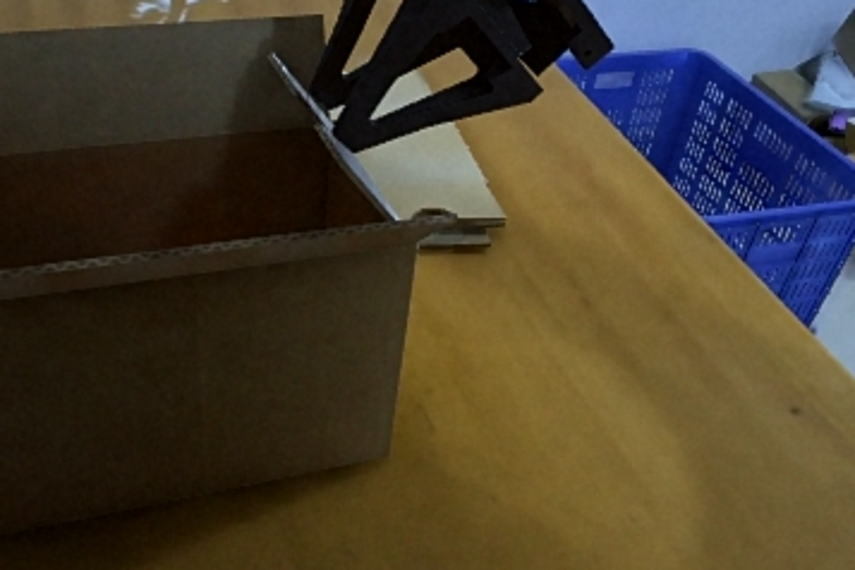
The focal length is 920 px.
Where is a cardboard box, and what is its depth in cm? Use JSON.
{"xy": [128, 338], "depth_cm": 35.5}
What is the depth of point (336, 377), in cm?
40.5
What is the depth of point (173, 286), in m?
0.346
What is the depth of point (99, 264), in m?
0.289
